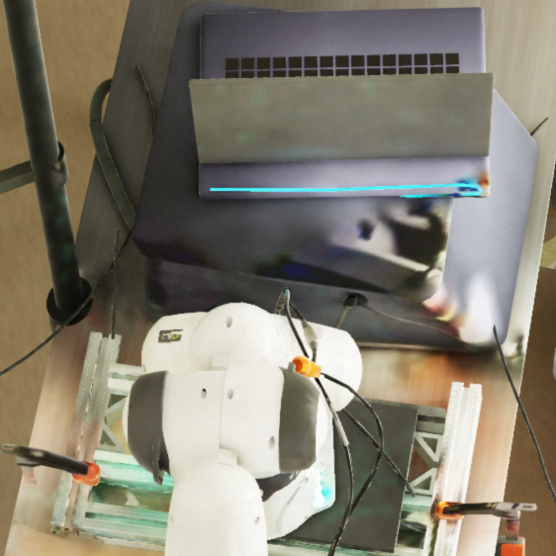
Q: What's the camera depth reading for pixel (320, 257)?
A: 4.42 meters.
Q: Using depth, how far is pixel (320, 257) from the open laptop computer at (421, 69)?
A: 0.29 meters.
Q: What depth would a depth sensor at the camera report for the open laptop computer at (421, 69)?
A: 4.53 meters.
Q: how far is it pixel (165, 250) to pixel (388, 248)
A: 0.28 meters.
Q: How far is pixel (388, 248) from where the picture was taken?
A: 4.42 meters.
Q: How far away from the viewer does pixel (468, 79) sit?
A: 4.24 meters.
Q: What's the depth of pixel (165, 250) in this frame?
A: 4.43 meters.
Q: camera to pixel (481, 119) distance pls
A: 4.35 meters.
